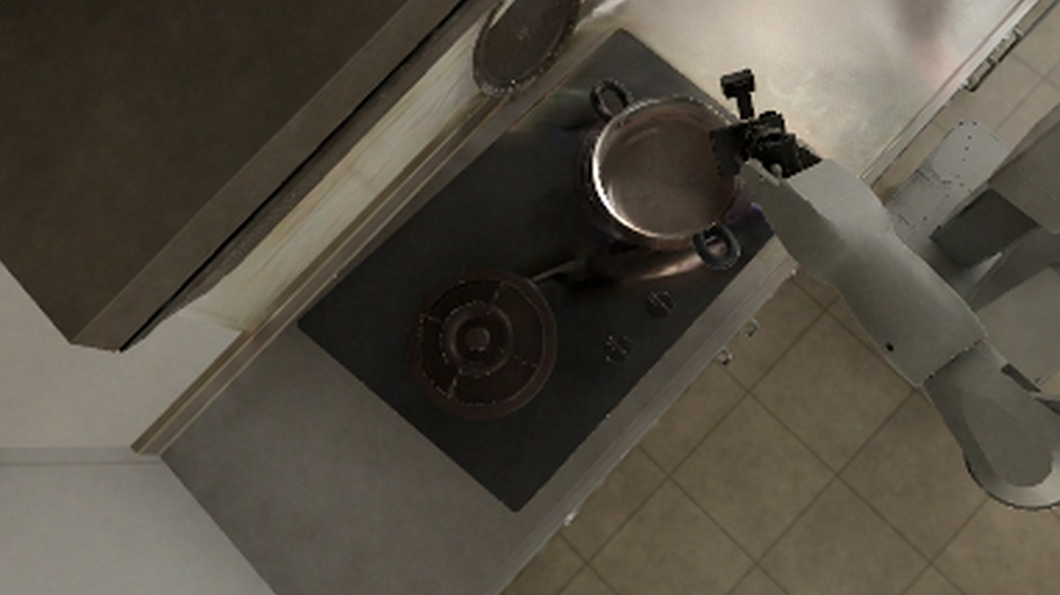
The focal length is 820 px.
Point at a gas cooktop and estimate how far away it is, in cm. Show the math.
Location: (527, 237)
Edge pixels: (462, 171), (662, 355)
Apparent size = sqrt((662 - 462)^2 + (355 - 171)^2) = 272 px
Physical size ≈ 47.5 cm
Depth = focal length * physical size / apparent size = 820 * 47.5 / 272 = 143.2 cm
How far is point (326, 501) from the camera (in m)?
1.341
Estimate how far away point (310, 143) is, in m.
0.651
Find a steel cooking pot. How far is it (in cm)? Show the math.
Location: (657, 154)
Edge pixels: (666, 95), (666, 250)
Apparent size = 250 - 95 = 155 px
Physical size ≈ 24.0 cm
Depth = focal length * physical size / apparent size = 820 * 24.0 / 155 = 127.0 cm
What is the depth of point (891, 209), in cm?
195.8
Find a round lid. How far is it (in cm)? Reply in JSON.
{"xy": [552, 18], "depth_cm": 139.7}
